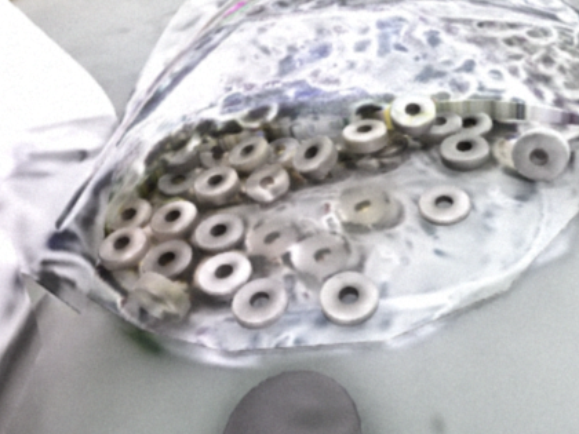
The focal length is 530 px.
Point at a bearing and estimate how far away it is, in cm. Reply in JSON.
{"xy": [241, 156], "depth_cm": 23.1}
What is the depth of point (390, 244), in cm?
18.6
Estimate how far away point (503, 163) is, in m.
0.207
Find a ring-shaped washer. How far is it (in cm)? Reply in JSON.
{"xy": [236, 262], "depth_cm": 18.8}
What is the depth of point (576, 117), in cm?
21.5
